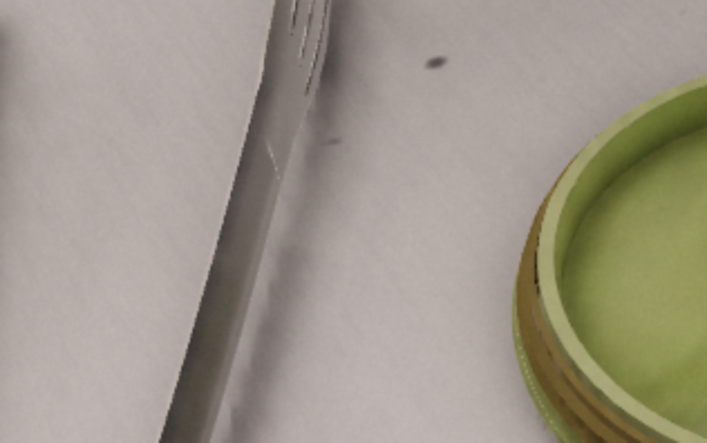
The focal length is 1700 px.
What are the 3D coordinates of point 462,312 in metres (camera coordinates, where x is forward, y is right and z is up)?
(0.325, 0.021, -0.017)

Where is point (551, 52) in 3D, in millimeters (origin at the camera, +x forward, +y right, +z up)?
(376, 43, 37)

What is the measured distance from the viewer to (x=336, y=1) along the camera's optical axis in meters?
0.401

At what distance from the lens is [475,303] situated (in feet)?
1.069

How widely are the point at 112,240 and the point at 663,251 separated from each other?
11.4cm

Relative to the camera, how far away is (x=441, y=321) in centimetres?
32.4

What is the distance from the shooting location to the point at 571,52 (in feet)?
1.229

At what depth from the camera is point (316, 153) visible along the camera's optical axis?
36.4 centimetres

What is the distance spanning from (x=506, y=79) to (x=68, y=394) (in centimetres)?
11.8

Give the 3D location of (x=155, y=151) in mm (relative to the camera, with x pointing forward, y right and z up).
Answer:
(373, -43, 15)

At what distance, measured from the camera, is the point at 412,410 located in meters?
0.309

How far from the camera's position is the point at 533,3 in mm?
389

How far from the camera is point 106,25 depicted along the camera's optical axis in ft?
1.339

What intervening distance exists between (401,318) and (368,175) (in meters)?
0.042

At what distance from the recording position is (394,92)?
1.227 ft
